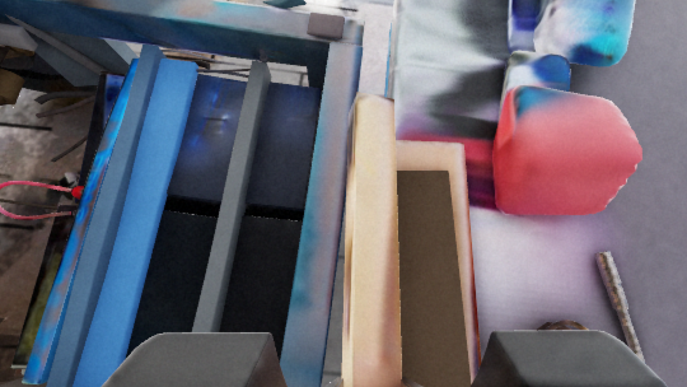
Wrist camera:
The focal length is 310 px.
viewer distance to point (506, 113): 252 mm
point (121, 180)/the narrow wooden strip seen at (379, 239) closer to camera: the narrow wooden strip seen at (379, 239)
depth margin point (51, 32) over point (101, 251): 120 mm
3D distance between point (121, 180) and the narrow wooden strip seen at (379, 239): 479 mm
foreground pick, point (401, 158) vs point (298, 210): point (401, 158)
